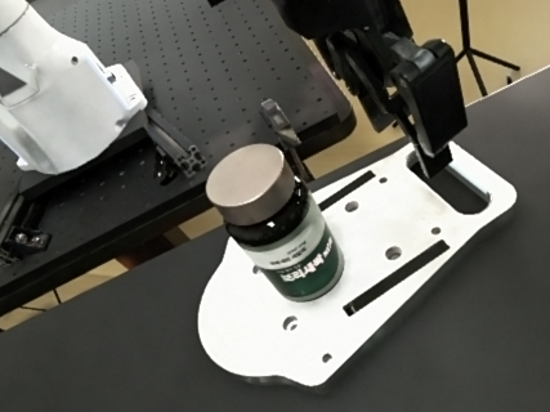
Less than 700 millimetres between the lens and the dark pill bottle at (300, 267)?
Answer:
Yep
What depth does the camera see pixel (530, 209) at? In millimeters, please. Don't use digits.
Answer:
Three hundred thirty-one millimetres
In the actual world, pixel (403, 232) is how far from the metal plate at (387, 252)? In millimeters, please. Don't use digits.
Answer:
Twenty-two millimetres
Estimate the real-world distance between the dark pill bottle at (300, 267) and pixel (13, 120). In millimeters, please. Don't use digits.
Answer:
Four hundred twenty-five millimetres
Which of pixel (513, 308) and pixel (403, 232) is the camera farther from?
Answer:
Pixel (403, 232)
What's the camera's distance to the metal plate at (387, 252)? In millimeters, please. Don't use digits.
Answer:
Three hundred forty-five millimetres
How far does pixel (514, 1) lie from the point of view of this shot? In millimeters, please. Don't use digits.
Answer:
One thousand eight hundred thirteen millimetres
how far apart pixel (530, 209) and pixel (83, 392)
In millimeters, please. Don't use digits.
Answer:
Four hundred twenty-eight millimetres
